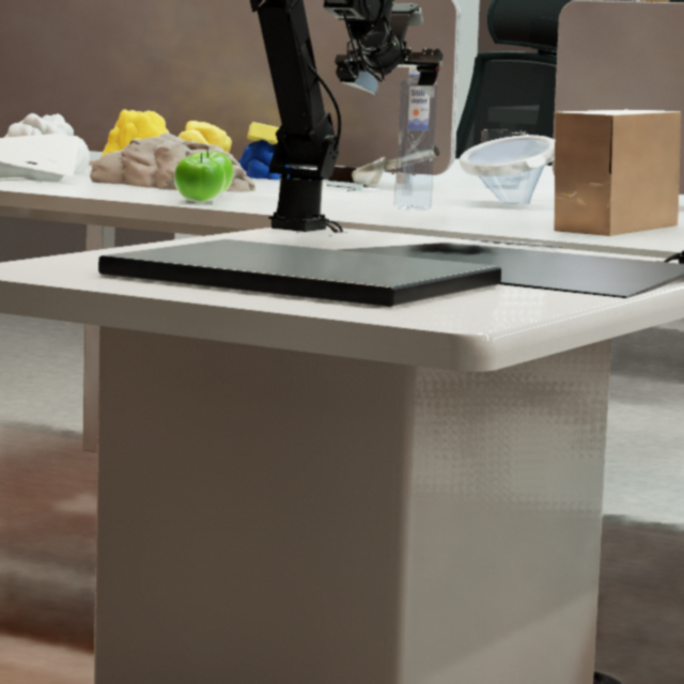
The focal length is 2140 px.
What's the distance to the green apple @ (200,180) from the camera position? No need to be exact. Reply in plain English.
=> 3.3 metres from the camera.
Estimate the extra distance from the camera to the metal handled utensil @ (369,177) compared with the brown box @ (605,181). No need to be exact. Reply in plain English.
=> Estimated 0.7 metres.
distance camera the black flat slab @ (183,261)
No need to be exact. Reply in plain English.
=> It's 2.4 metres away.
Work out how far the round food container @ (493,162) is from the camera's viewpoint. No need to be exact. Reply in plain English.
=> Estimated at 3.5 metres.
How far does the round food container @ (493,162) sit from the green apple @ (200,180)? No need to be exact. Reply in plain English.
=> 0.5 metres or so.
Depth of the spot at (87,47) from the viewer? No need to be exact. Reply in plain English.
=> 4.2 metres, roughly.
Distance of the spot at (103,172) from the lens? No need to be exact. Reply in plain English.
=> I'd estimate 3.7 metres.
